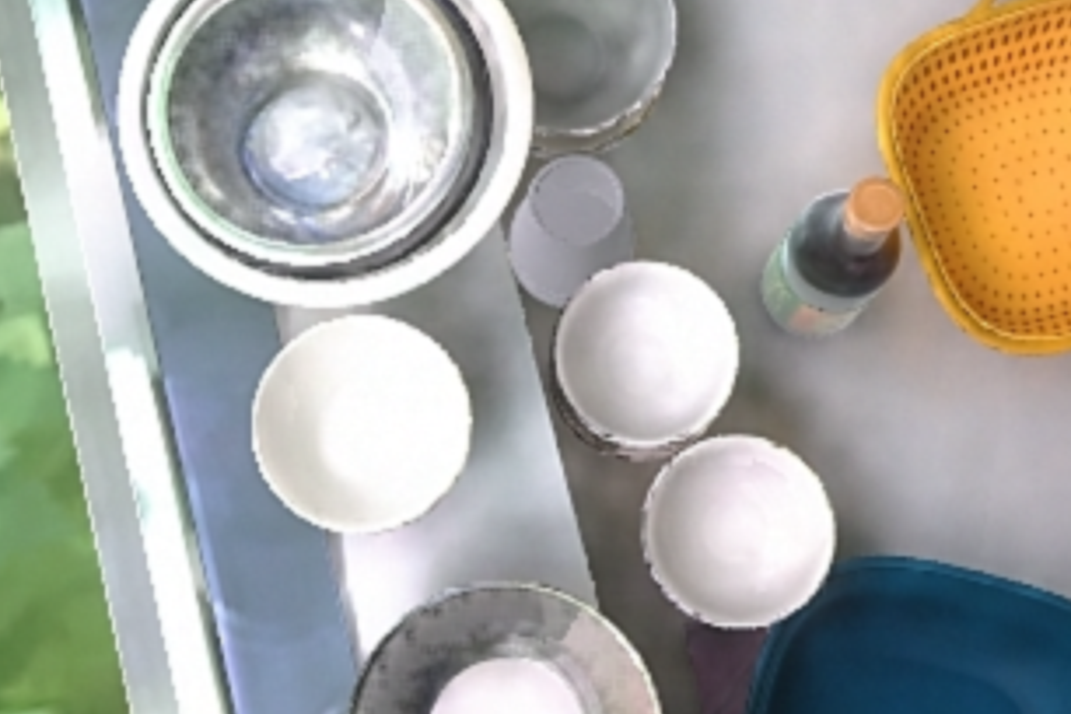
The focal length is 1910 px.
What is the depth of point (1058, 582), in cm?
124.6
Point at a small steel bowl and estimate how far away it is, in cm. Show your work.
Location: (299, 120)
Edges: (151, 108), (475, 108)
Apparent size = 475 - 151 = 324 px
Actual size: about 17.8 cm
Distance = focal length * actual size / apparent size = 1910 * 17.8 / 324 = 104.9 cm
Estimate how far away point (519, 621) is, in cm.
106.2
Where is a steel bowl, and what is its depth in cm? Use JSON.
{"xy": [558, 628], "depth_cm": 105.7}
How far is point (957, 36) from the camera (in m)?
1.236
